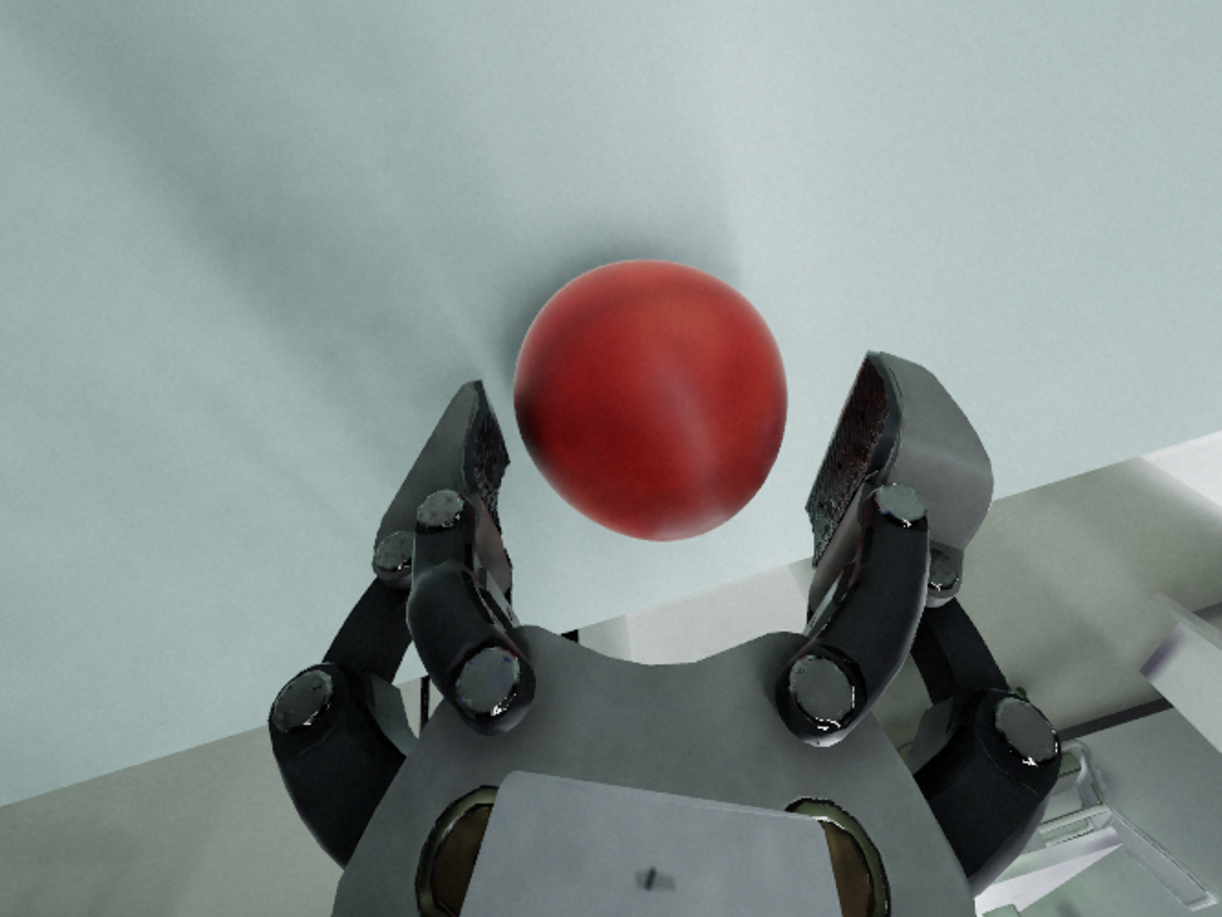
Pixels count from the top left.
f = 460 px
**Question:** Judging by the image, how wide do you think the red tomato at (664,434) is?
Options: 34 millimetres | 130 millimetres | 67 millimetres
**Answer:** 67 millimetres

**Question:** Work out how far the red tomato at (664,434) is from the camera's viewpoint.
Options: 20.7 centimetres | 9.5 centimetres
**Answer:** 9.5 centimetres

